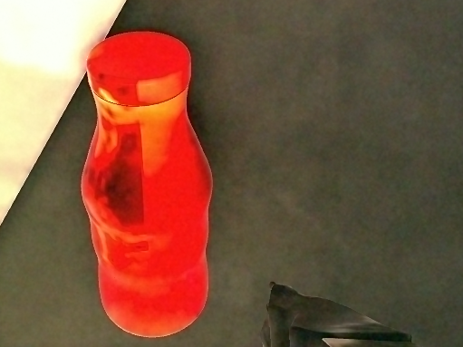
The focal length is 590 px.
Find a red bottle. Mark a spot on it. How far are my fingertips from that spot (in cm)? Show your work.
Where the fingertips would meet: at (129, 306), depth ~ 11.0 cm
Red bottle: at (131, 159), depth ~ 12.1 cm
Ahead = object depth - fingertip depth = 12.1 - 11.0 = 1.1 cm
Right of the fingertips ~ 0.0 cm
Down from the fingertips ~ -2.7 cm
Straight-line distance = sqrt(ahead**2 + right**2 + down**2) = sqrt(1.1**2 + 0.0**2 + (-2.7)**2) = 2.9 cm
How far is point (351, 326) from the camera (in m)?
0.083
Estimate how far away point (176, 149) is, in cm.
12.3
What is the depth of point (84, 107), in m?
0.145
